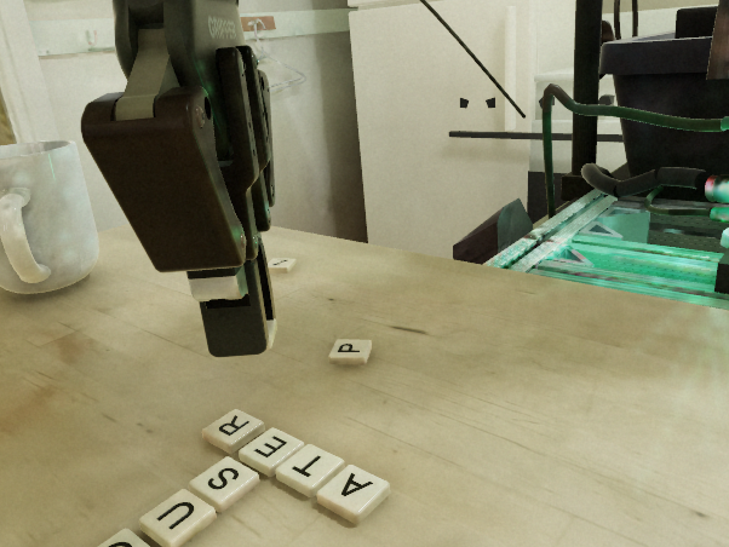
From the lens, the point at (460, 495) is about 21.0 cm away.
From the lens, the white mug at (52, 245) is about 40.9 cm away.
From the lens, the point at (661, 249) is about 50.0 cm away.
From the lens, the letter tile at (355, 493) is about 20.8 cm away.
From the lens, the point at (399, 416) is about 25.6 cm away.
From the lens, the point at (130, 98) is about 14.5 cm away.
